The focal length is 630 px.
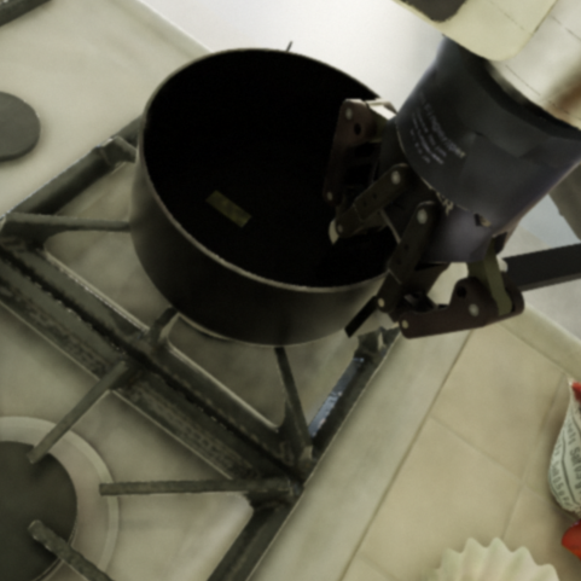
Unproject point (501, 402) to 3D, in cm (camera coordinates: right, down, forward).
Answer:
(15.6, 8.3, 46.6)

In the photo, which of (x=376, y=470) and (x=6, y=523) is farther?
(x=376, y=470)

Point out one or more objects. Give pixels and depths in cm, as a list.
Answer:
- stove grate (29,228): 40.9 cm

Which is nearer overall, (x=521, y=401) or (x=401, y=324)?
(x=401, y=324)

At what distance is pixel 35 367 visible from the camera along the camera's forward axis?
0.415 m

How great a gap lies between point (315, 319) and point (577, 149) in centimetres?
17.8

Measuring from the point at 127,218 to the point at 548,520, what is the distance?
1.227ft

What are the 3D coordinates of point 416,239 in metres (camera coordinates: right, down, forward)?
(0.058, -0.024, 0.295)

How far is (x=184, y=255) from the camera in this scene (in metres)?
0.341

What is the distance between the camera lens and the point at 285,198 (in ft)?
1.540

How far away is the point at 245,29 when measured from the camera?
2.103 meters

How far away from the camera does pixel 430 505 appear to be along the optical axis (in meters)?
0.406

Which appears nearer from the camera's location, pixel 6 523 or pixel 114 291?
pixel 6 523

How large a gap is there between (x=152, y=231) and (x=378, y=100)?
5.56 inches

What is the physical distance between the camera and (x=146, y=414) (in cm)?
39.5

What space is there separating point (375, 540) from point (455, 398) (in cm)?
12.4

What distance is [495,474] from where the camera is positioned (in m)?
0.433

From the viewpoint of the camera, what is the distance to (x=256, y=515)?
0.381 meters
